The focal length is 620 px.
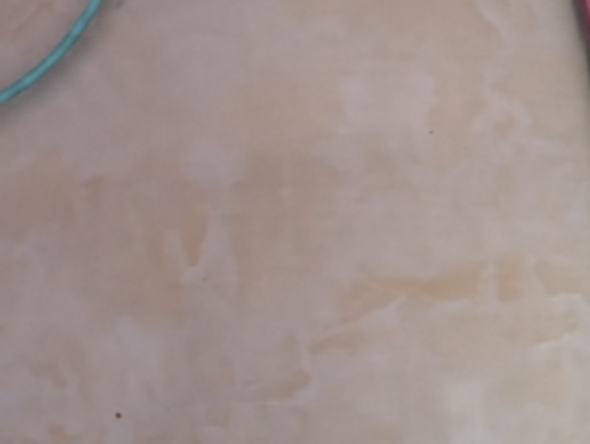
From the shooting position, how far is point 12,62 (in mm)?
182

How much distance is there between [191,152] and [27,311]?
0.065 metres

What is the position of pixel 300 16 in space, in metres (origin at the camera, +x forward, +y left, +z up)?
(0.177, -0.001, 0.061)

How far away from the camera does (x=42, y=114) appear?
177 millimetres

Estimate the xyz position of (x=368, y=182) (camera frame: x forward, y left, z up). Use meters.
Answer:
(0.166, -0.019, 0.011)

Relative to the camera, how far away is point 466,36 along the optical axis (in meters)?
0.172

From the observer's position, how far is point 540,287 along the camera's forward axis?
6.18 inches

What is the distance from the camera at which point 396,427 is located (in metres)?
0.153

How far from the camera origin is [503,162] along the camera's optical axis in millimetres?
164

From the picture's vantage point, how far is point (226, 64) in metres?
0.175

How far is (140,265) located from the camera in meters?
0.166

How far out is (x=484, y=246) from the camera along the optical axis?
0.525 feet

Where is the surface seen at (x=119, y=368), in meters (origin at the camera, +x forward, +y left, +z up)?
(0.161, 0.048, -0.039)
